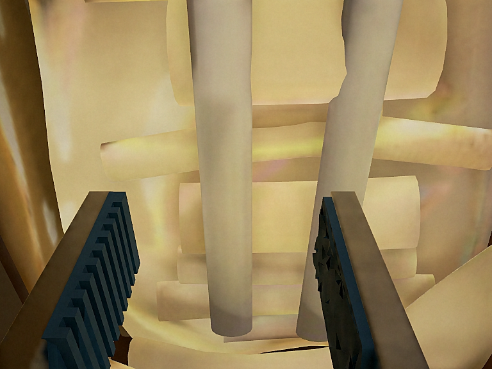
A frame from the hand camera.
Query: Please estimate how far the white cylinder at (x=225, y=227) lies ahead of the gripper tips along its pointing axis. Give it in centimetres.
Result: Something like 2.3 centimetres.
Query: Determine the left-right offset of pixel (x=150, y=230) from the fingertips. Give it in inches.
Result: Approximately 1.4 inches left.
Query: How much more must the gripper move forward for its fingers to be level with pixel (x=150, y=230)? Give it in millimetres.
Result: 53 millimetres from the fingertips.
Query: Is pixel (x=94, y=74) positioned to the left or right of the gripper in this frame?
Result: Left!
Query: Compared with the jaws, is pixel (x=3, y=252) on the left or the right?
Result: Pixel (x=3, y=252)? left.
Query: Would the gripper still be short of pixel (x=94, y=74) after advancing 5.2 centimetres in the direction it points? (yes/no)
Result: Yes
